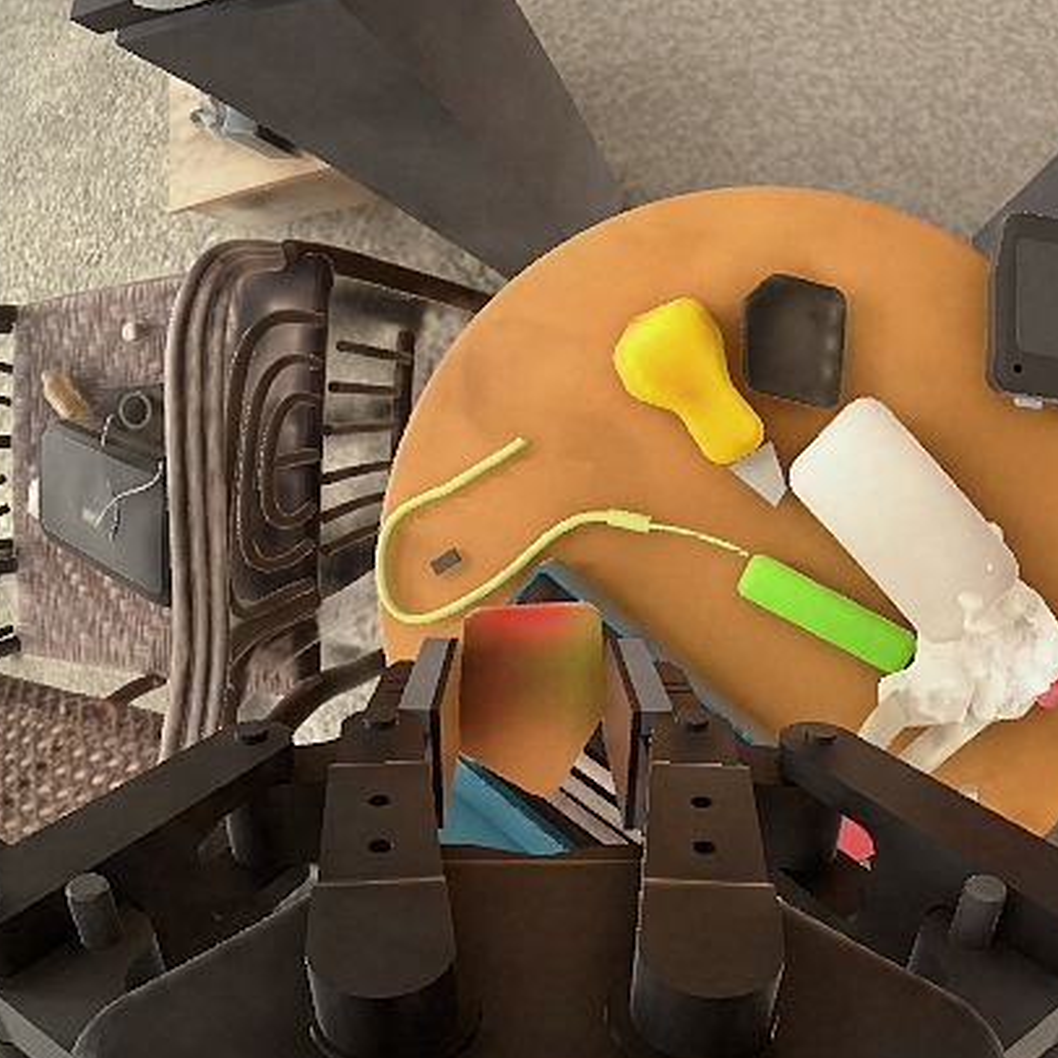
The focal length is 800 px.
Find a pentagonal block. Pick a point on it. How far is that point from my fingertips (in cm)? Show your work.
Where the fingertips would meet: at (533, 696), depth ≈ 15.4 cm
Pentagonal block: at (548, 665), depth ≈ 15.4 cm
Forward = object depth - fingertip depth = 15.4 - 15.4 = 0.0 cm
Right of the fingertips ≈ 0.3 cm
Down from the fingertips ≈ -0.6 cm
Distance = √(forward² + right² + down²) = √(0.0² + 0.3² + (-0.6)²) = 0.7 cm
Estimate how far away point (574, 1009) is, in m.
0.061
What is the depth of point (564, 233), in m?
0.749
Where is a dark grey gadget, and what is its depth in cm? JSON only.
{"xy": [1043, 337], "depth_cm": 22.4}
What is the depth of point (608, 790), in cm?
29.4
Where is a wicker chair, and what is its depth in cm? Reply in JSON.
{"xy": [222, 629], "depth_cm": 58.0}
